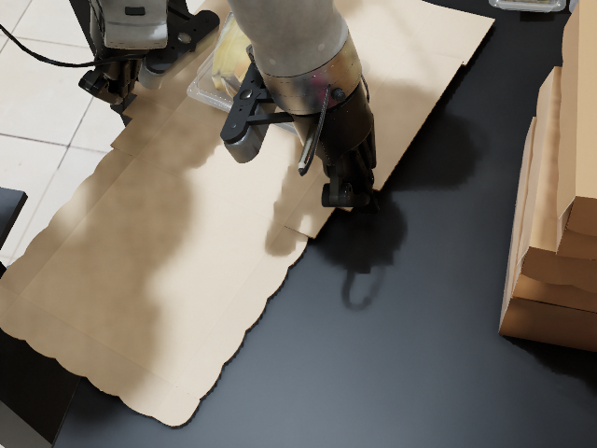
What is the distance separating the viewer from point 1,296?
34.88 inches

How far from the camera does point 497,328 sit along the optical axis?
0.812 meters

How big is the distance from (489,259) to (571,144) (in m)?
0.246

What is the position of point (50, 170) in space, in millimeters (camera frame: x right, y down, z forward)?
(-625, -135, 2042)

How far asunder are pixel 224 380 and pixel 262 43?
339 mm

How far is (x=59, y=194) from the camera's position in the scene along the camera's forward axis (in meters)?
2.001

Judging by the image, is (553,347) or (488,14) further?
(488,14)

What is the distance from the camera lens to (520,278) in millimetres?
715

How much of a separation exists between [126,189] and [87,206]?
0.049 metres

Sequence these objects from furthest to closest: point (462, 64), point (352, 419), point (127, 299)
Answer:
point (462, 64)
point (127, 299)
point (352, 419)

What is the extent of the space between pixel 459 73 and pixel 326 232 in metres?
0.279

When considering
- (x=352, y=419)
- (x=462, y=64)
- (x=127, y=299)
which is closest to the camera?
(x=352, y=419)

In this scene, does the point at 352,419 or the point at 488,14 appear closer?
the point at 352,419

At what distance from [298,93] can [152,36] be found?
0.678 ft

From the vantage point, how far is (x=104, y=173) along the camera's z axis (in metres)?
0.964

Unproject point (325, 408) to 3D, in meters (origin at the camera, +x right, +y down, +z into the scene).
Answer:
(0.026, 0.179, 0.786)

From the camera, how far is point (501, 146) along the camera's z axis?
3.061 ft

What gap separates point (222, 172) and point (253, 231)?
92mm

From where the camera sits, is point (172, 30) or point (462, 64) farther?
point (462, 64)

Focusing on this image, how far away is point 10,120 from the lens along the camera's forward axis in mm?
2140

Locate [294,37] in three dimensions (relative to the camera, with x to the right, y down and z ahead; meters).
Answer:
(-0.003, -0.153, 0.667)

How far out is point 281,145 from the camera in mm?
959

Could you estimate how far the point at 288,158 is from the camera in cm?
94.8
